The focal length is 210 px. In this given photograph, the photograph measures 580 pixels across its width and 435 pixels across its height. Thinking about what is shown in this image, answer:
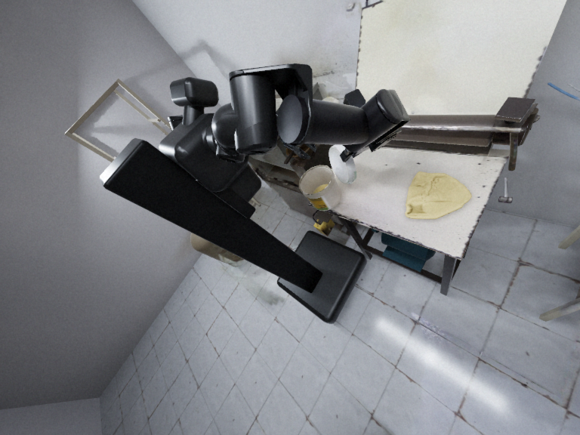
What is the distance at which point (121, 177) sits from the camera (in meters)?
0.60

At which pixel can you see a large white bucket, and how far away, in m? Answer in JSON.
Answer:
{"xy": [305, 183], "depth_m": 0.960}

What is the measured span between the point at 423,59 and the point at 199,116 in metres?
0.85

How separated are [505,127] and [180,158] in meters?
0.94

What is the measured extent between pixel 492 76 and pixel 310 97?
75.8 cm

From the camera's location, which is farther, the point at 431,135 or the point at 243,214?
the point at 243,214

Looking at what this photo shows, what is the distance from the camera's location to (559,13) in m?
0.56

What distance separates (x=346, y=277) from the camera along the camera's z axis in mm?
1520

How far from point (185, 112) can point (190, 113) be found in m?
0.02

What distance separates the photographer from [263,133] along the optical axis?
1.141 ft

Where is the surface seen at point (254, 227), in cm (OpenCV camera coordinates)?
(-17.2, 4.9, 100.3)

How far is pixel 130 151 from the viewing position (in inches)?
24.40

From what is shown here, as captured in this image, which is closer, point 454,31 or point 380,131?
point 380,131

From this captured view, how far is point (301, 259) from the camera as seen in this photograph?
1360 millimetres

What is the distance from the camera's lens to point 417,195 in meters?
0.76

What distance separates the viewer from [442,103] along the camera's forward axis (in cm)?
79.2

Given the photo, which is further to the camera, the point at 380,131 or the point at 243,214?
the point at 243,214

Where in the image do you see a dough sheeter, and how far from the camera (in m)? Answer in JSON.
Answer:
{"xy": [421, 136], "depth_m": 0.756}

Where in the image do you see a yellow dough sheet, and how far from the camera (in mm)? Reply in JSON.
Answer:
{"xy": [439, 195], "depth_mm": 729}

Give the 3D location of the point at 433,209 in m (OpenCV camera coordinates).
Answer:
(0.493, -0.027, 0.717)
